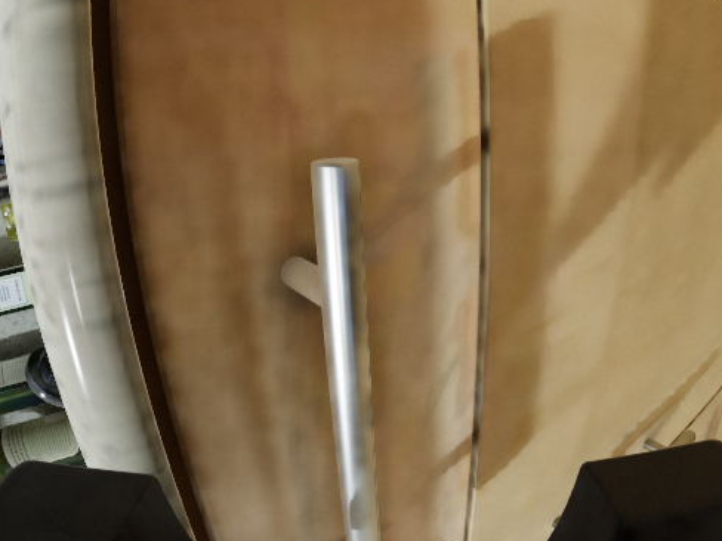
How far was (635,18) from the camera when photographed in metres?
0.227

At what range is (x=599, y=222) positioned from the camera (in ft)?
0.803

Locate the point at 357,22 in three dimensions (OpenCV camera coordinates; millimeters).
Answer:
(-2, -76, 145)

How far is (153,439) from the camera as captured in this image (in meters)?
0.109

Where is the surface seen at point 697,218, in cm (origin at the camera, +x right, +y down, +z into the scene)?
(25.1, -3.9, 32.7)

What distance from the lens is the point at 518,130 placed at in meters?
0.195

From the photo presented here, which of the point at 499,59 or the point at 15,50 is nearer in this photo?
the point at 15,50

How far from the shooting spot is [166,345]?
0.139 m

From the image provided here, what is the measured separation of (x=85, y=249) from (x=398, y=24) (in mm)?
118

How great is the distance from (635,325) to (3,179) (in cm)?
54.6

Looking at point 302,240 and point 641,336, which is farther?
point 641,336

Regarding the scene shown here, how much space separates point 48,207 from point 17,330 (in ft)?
2.184

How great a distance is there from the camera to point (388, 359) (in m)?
0.186

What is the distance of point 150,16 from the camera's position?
0.371 feet

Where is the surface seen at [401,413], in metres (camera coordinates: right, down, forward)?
(0.016, 0.056, 0.197)

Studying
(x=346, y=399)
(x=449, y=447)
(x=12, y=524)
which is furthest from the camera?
(x=449, y=447)

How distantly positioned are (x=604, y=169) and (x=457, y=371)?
0.416ft

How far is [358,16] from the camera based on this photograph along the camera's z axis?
0.145 m

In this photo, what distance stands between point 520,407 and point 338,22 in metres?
0.195

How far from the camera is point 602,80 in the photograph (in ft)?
0.723

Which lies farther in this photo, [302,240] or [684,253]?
[684,253]

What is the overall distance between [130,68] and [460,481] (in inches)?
8.70

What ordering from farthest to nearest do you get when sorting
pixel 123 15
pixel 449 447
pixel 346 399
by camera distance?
1. pixel 449 447
2. pixel 346 399
3. pixel 123 15
